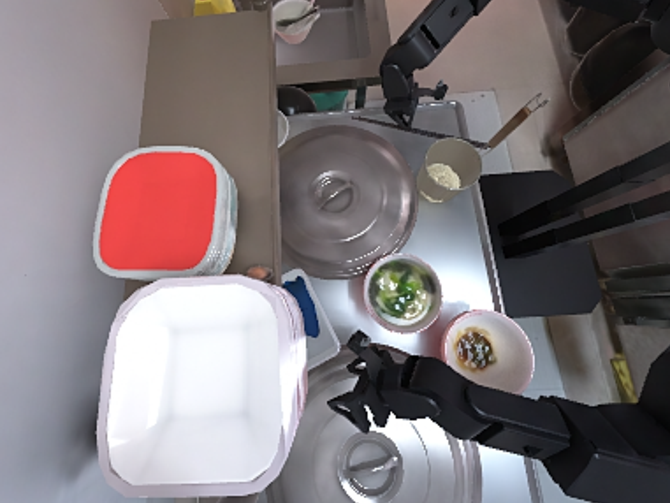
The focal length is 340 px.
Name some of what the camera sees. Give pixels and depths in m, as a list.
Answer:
- beige cylindrical container [458,150]: 0.827 m

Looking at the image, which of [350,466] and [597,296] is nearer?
[350,466]

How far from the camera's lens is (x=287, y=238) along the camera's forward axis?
84.1 cm

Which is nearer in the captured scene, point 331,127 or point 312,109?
point 331,127

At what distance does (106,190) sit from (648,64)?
1798mm

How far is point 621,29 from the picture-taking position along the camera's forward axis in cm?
148.6

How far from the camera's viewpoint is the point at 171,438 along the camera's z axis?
333mm

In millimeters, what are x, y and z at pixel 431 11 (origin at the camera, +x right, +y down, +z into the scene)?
(182, -490, 627)

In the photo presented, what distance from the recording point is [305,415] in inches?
31.40

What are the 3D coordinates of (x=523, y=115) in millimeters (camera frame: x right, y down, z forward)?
(335, -262, 617)

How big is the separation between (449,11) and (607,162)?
44.65 inches

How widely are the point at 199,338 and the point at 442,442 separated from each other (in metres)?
0.642

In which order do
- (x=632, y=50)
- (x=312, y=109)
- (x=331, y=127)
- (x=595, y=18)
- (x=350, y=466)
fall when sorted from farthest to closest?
(x=595, y=18), (x=632, y=50), (x=312, y=109), (x=331, y=127), (x=350, y=466)

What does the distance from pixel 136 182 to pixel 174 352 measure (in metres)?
0.260

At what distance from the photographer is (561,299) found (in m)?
1.432

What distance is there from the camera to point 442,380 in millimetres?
525

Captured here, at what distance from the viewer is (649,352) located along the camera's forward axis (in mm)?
1361

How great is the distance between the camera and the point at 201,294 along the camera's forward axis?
33.7 cm
